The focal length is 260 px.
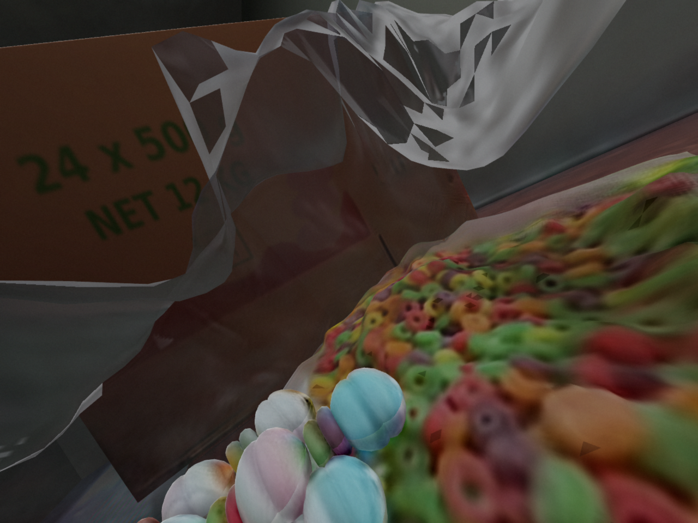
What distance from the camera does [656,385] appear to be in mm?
67

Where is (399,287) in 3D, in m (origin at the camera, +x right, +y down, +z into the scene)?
(0.043, 0.022, 0.220)

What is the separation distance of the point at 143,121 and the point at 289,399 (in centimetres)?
43.0

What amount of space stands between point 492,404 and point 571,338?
44mm

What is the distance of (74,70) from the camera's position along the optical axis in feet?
1.093

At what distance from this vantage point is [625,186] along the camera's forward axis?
17.7 cm

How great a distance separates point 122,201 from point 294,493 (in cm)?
40.7

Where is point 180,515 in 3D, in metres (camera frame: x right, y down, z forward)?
(-0.055, 0.083, 0.085)

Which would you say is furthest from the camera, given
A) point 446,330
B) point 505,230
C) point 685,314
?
point 505,230

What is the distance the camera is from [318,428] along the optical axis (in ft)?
0.309

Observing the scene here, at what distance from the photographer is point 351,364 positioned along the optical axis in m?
0.201

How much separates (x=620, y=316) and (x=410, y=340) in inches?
4.06

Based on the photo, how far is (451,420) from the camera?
0.106m

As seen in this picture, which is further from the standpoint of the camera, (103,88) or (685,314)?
(103,88)

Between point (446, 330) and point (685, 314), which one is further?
point (446, 330)

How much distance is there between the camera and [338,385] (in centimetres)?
10.0

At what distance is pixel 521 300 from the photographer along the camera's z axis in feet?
0.524

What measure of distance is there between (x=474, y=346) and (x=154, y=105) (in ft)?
1.593

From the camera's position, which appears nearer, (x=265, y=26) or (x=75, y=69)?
(x=75, y=69)

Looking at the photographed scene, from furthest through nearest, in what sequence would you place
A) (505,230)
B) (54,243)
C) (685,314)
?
(54,243), (505,230), (685,314)

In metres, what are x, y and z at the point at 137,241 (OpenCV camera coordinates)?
(-0.275, -0.026, 0.340)

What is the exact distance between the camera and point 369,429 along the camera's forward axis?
86mm

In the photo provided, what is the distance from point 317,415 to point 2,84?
1.697 feet
